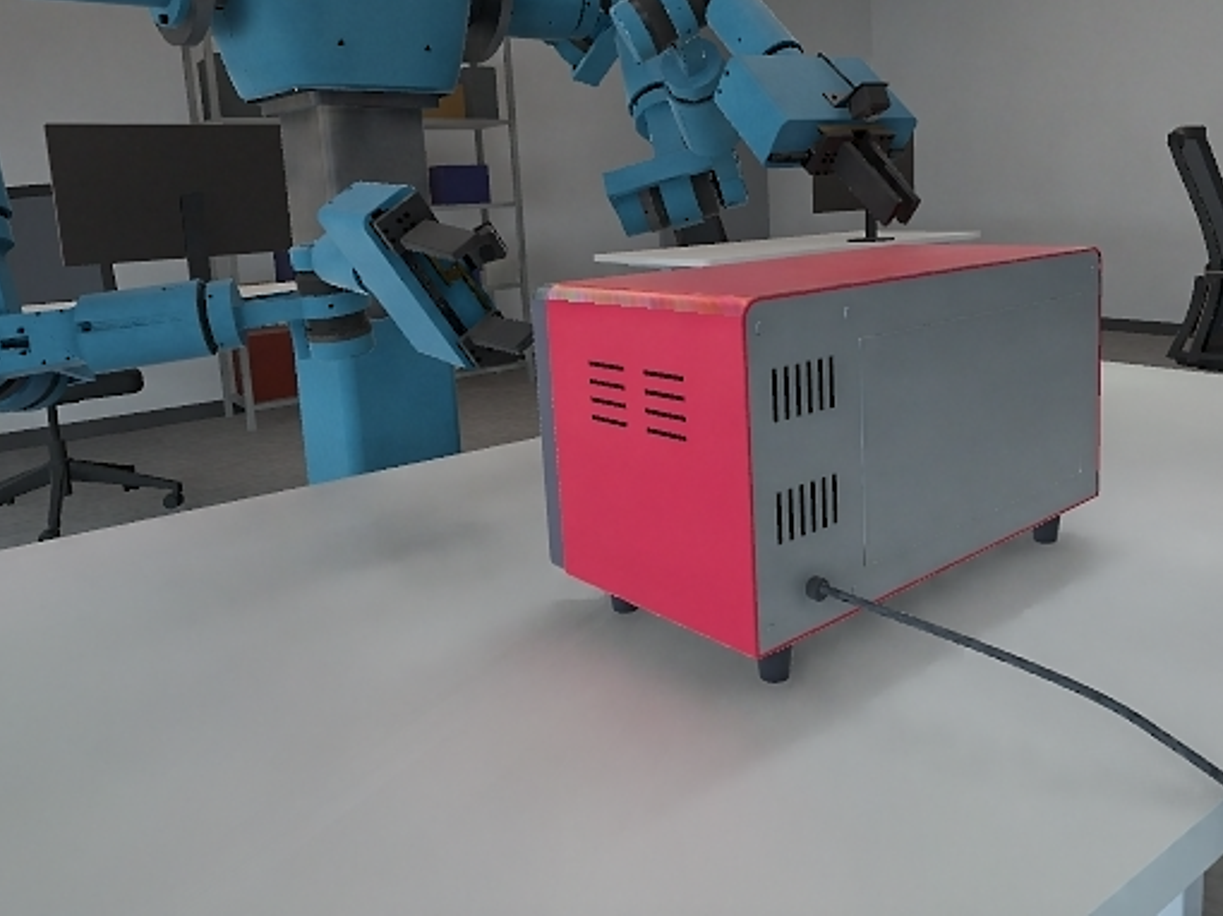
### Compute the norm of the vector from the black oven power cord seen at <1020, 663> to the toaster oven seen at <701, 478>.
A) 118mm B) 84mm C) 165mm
C

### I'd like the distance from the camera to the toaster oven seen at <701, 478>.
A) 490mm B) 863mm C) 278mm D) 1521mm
A

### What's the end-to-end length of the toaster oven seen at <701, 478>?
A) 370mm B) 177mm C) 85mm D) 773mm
A

